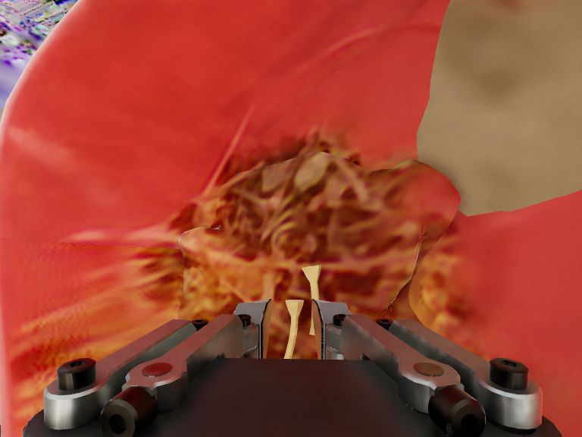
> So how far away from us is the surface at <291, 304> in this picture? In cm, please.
Approximately 18.6 cm.
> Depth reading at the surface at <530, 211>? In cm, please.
Approximately 16.2 cm.
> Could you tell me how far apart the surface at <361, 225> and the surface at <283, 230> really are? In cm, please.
Approximately 5.0 cm.
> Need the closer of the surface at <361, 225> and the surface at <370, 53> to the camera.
The surface at <361, 225>.
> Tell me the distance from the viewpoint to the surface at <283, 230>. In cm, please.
Approximately 21.3 cm.
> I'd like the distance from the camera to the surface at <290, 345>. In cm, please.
Approximately 18.6 cm.
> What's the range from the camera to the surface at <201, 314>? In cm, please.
Approximately 22.5 cm.
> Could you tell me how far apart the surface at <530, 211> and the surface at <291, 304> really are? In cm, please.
Approximately 12.3 cm.
